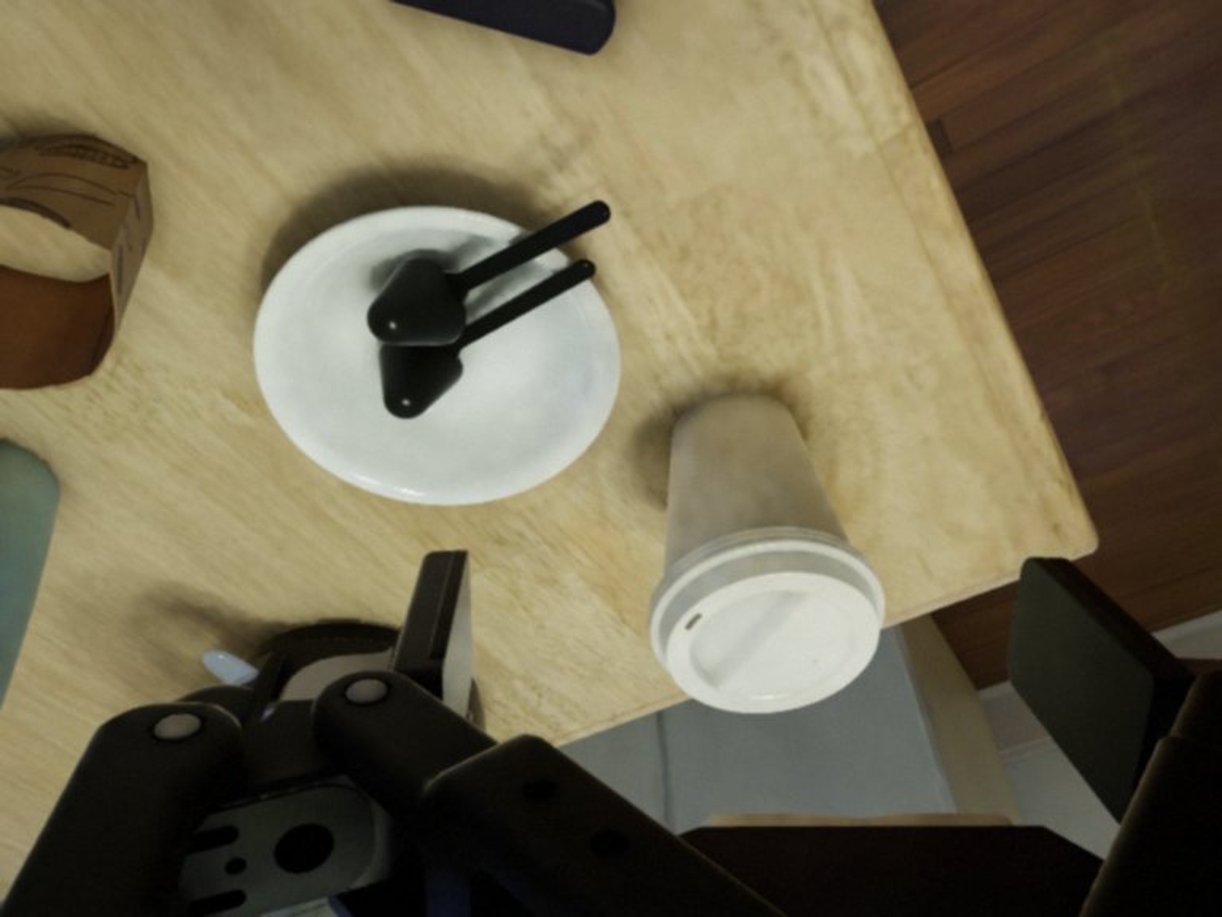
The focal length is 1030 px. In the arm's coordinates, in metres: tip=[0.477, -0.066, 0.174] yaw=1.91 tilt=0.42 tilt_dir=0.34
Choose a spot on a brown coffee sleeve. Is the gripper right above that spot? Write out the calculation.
Brown coffee sleeve: at (83, 182)
Where the gripper would land: (652, 34)
Error right in the image: about -0.190 m
Error up in the image: about -0.040 m
Image right, in the arm's axes = (cos(yaw), sin(yaw)) = (cos(1.91), sin(1.91)) = (-0.333, 0.943)
Image up, in the arm's axes = (-sin(yaw), cos(yaw)) = (-0.943, -0.333)
Move = error right * image right + error up * image up = -0.190 * (-0.333, 0.943) + (-0.040) * (-0.943, -0.333) = (0.101, -0.166) m
Target = tip + move = (0.477, -0.066) + (0.101, -0.166) = (0.578, -0.232) m
Length of the move = sqrt(0.101^2 + (-0.166)^2) = 0.194 m
Lined up (within 0.02 m)? 0.194 >= 0.02, so no
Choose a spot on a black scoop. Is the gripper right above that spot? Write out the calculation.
Black scoop: at (425, 303)
Where the gripper would land: (652, 34)
Error right in the image: about -0.080 m
Error up in the image: about -0.085 m
Image right, in the arm's axes = (cos(yaw), sin(yaw)) = (cos(1.91), sin(1.91)) = (-0.333, 0.943)
Image up, in the arm's axes = (-sin(yaw), cos(yaw)) = (-0.943, -0.333)
Move = error right * image right + error up * image up = -0.080 * (-0.333, 0.943) + (-0.085) * (-0.943, -0.333) = (0.107, -0.047) m
Target = tip + move = (0.477, -0.066) + (0.107, -0.047) = (0.584, -0.113) m
Length of the move = sqrt(0.107^2 + (-0.047)^2) = 0.117 m
Lined up (within 0.02 m)? 0.117 >= 0.02, so no
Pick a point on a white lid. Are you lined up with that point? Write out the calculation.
White lid: at (766, 621)
Where the gripper would land: (652, 34)
Error right in the image: about 0.046 m
Error up in the image: about -0.171 m
Image right, in the arm's axes = (cos(yaw), sin(yaw)) = (cos(1.91), sin(1.91)) = (-0.333, 0.943)
Image up, in the arm's axes = (-sin(yaw), cos(yaw)) = (-0.943, -0.333)
Move = error right * image right + error up * image up = 0.046 * (-0.333, 0.943) + (-0.171) * (-0.943, -0.333) = (0.146, 0.100) m
Target = tip + move = (0.477, -0.066) + (0.146, 0.100) = (0.623, 0.034) m
Length of the move = sqrt(0.146^2 + 0.100^2) = 0.177 m
Lined up (within 0.02 m)? 0.177 >= 0.02, so no
